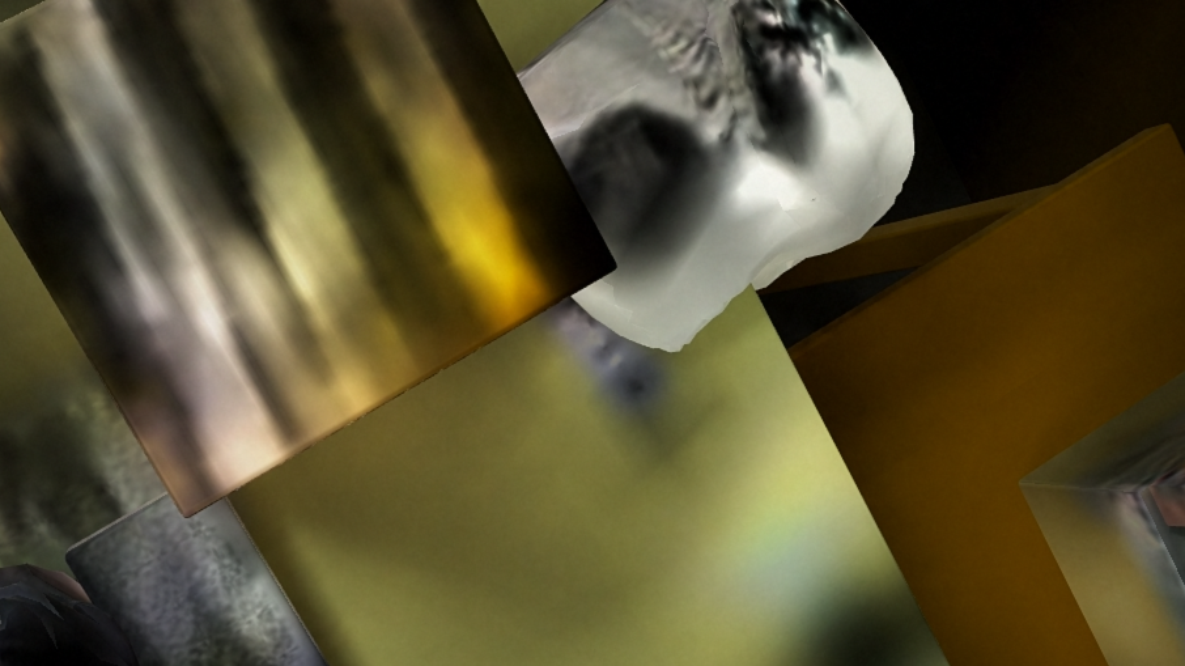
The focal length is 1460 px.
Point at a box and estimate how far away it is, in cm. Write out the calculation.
Location: (314, 199)
Opposite edges: (49, 293), (494, 35)
Size in pixels = √((494 − 49)² + (293 − 35)²) = 514 px
Physical size ≈ 18.7 cm
Distance = focal length × physical size / size in pixels = 1460 × 18.7 / 514 = 53.1 cm
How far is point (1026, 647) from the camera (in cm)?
108.5
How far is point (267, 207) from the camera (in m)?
0.524
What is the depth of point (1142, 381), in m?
1.098
